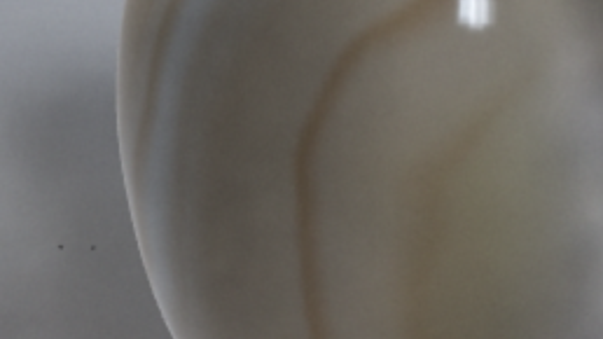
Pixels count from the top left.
How far back from the lens is the spot at pixel <33, 239>, in centimeters? Answer in JSON. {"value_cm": 31.9}
Can you tell if the spot at pixel <491, 153> is more than 20 cm away from the camera? Answer in JSON. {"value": false}
Tell me if the spot at pixel <111, 45> is nearer to the camera than 70 cm. Answer in JSON. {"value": true}
Which is the far one, the spot at pixel <111, 295> or the spot at pixel <216, 52>? Answer in JSON. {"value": "spot at pixel <111, 295>"}
Determine the distance from the spot at pixel <120, 52> to the spot at pixel <491, 153>. In centimeters, please. Answer in JSON. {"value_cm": 4.8}
